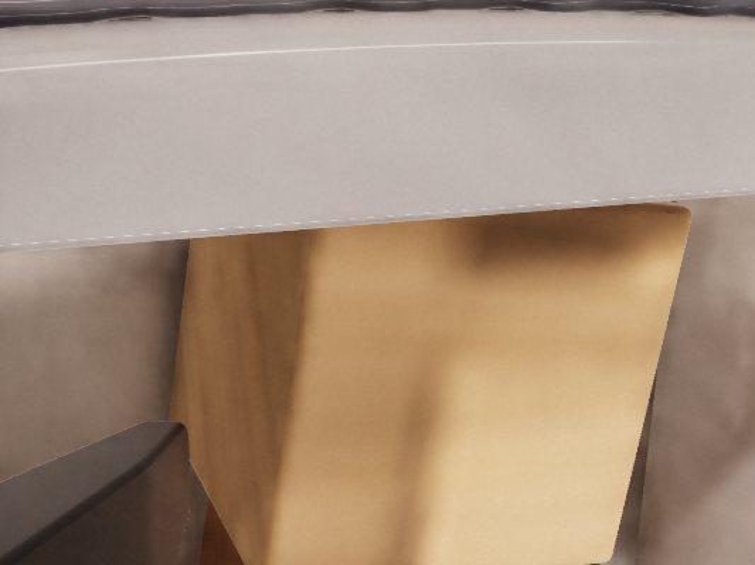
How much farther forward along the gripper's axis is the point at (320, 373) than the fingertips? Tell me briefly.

About 1.0 cm.

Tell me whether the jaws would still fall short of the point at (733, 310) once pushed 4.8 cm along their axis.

yep

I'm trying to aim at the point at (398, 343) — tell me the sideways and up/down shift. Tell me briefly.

Approximately 0.9 cm left and 1.1 cm up.

